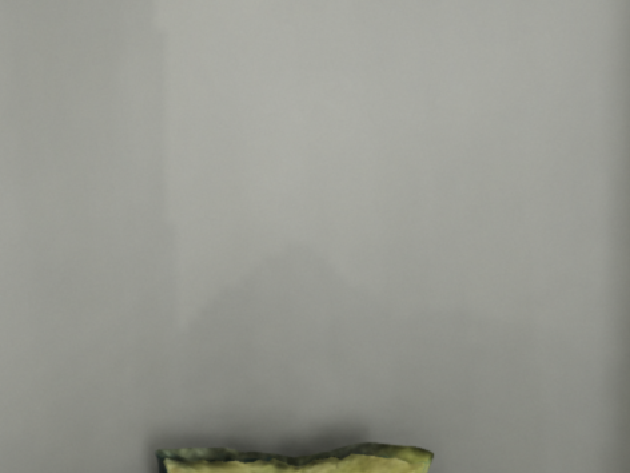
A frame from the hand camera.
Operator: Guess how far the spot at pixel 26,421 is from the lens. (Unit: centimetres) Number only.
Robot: 19.5
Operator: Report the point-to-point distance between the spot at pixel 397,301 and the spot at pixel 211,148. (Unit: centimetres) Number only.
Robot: 5.1
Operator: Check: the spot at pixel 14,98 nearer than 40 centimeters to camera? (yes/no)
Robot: yes
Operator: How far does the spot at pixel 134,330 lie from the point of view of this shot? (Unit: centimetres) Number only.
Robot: 19.3
